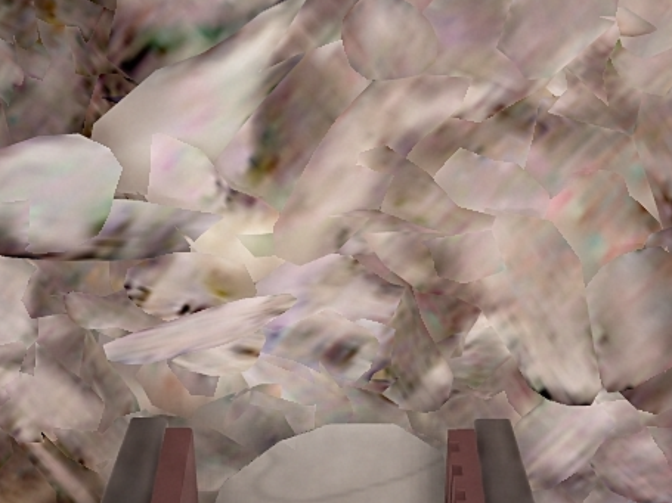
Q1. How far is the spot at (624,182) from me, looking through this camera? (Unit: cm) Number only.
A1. 14.7

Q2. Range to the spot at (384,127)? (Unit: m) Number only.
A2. 0.140

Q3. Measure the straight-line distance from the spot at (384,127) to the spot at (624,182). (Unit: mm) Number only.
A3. 30

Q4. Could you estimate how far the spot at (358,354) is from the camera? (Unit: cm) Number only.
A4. 15.9

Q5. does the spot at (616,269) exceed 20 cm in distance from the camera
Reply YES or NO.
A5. NO

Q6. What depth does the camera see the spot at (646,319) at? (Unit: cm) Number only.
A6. 14.2

